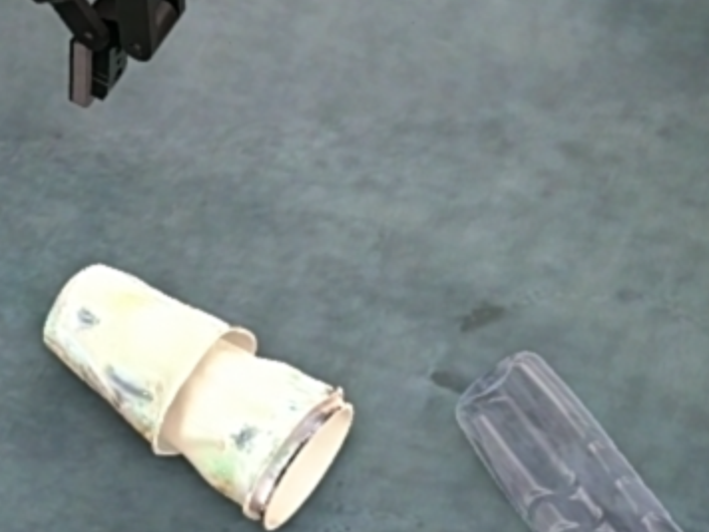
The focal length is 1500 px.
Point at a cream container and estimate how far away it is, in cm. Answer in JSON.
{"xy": [305, 473], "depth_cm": 77.6}
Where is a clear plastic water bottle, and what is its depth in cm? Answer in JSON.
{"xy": [536, 453], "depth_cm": 74.4}
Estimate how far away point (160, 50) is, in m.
0.893
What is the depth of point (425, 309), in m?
0.831
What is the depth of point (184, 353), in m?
0.727
